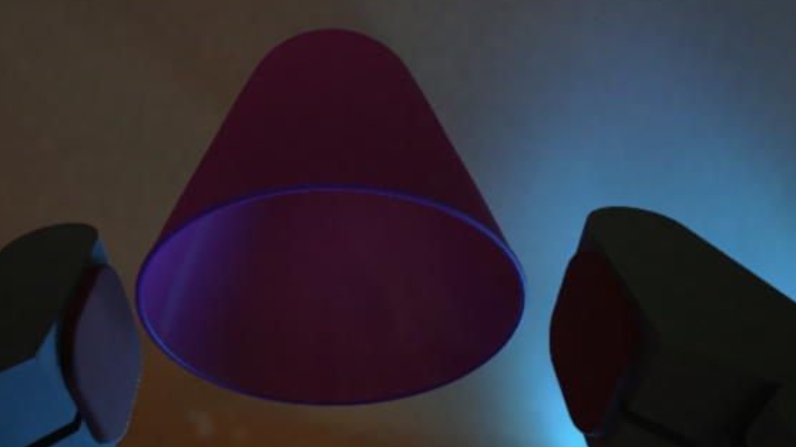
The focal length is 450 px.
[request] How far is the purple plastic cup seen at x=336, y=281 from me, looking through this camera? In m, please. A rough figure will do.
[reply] 0.14 m
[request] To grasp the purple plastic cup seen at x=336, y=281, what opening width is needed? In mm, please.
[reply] 75 mm
